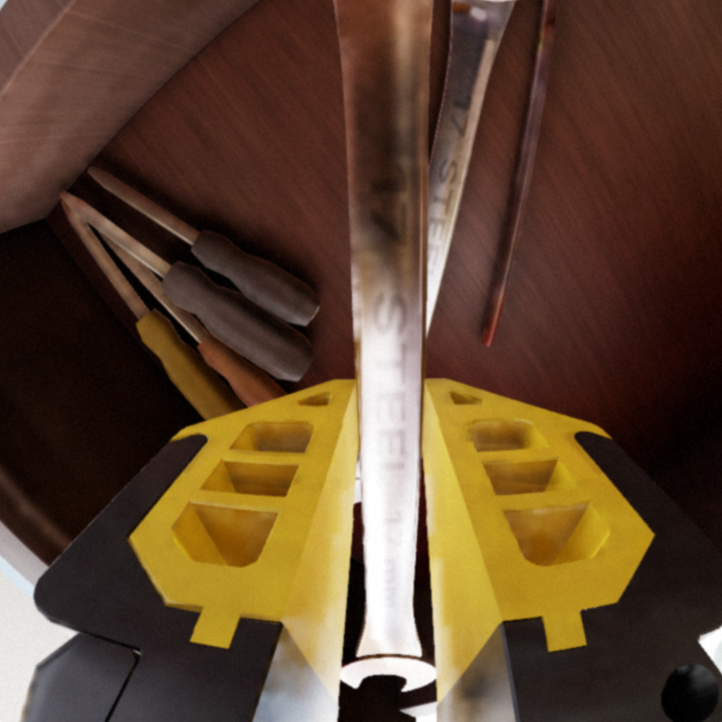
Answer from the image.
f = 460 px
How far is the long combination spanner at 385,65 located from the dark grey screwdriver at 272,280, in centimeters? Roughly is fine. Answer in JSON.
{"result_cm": 11}

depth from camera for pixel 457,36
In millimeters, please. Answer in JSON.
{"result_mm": 127}

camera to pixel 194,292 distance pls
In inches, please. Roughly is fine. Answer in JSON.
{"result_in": 7}

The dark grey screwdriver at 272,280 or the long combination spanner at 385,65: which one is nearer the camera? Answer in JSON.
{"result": "long combination spanner"}

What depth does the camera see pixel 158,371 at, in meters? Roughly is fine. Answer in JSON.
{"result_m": 0.20}

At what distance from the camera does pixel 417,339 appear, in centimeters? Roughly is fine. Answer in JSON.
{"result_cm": 9}

